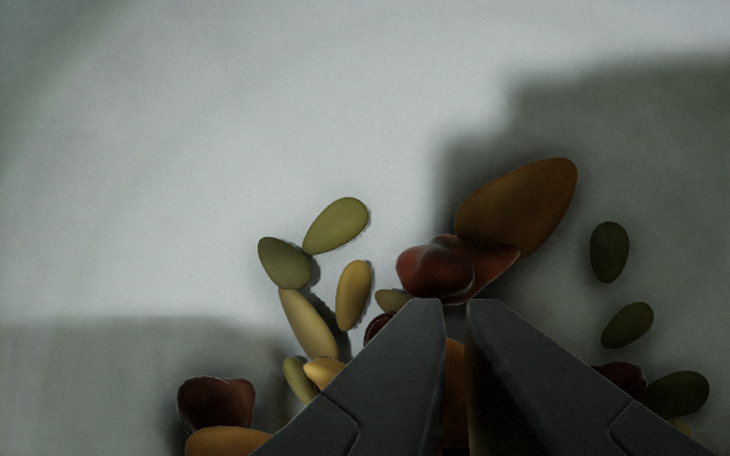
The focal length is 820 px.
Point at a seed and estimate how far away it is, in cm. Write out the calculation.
Pixel: (307, 328)
Opposite edges: (273, 237), (329, 358)
Apparent size = √((329 - 273)² + (358 - 237)²) = 133 px
Actual size ≈ 2.1 cm
Depth = focal length × actual size / apparent size = 820 × 2.1 / 133 = 12.9 cm
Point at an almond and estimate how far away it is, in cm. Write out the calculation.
Pixel: (525, 204)
Opposite edges: (483, 242), (567, 158)
Apparent size = √((567 - 483)² + (242 - 158)²) = 119 px
Actual size ≈ 1.8 cm
Depth = focal length × actual size / apparent size = 820 × 1.8 / 119 = 12.4 cm
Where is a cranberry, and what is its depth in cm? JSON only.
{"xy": [429, 276], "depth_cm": 11.8}
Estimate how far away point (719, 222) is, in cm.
12.5
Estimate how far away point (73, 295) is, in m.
0.12
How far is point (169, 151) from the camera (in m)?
0.12
